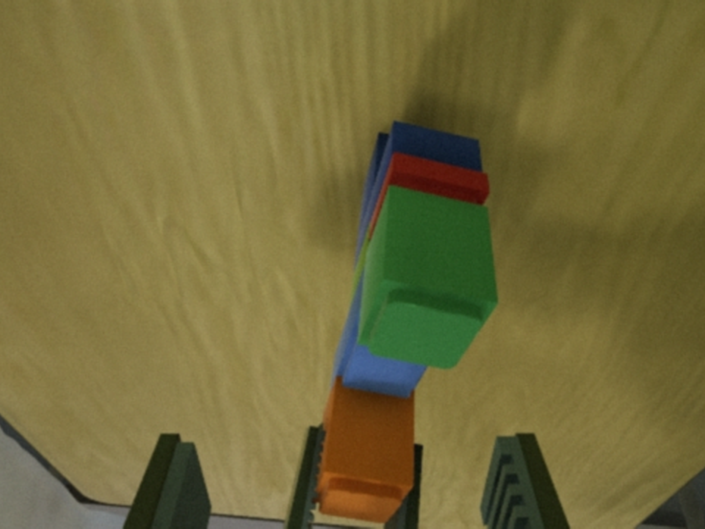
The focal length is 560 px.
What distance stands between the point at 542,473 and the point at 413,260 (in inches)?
2.69

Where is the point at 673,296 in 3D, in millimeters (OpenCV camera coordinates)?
(179, 18, 309)

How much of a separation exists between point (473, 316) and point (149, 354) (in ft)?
1.058

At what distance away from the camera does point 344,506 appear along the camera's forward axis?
203 millimetres

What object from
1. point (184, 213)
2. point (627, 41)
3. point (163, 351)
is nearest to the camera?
point (627, 41)

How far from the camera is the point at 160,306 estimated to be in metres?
0.362

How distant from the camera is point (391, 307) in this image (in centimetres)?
14.6

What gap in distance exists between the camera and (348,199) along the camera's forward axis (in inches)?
10.97

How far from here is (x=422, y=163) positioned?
7.00 inches

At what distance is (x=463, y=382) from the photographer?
39.7 centimetres

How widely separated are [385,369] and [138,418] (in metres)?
0.362

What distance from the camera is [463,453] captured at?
1.582ft

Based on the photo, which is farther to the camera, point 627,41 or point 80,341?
point 80,341

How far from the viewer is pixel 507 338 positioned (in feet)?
1.158

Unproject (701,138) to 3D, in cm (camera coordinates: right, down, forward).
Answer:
(14.8, -5.3, 23.5)

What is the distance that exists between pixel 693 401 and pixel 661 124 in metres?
0.246
